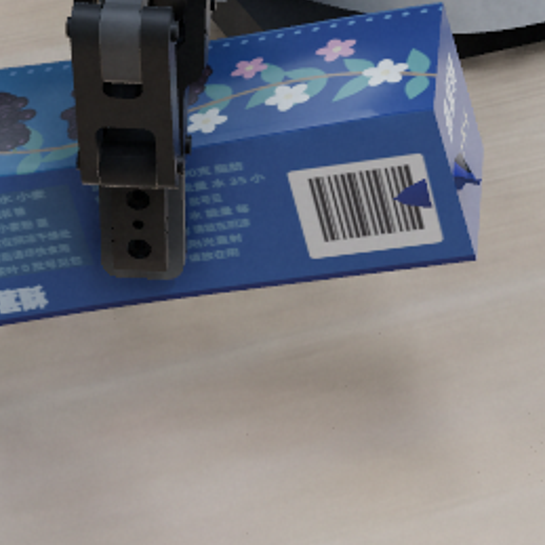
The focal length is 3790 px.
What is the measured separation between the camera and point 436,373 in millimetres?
1093

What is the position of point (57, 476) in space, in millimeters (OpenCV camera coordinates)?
(-60, 57, 1054)

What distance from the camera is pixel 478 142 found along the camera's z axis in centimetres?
103.9

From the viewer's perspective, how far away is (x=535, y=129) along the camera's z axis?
3.971ft

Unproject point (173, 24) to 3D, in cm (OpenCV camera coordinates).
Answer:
(-2.4, -6.1, 92.3)

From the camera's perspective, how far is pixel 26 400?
108.5 cm

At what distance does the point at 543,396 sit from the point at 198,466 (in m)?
0.103

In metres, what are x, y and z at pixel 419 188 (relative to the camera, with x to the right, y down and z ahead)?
(0.039, -0.022, 0.990)

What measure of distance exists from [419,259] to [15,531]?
0.134 m

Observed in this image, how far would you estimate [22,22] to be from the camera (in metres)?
1.277

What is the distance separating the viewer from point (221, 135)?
989mm

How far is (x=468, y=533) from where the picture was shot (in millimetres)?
1027

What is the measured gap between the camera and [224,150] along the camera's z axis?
98.8 cm

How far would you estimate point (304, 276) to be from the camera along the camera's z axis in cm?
101.1
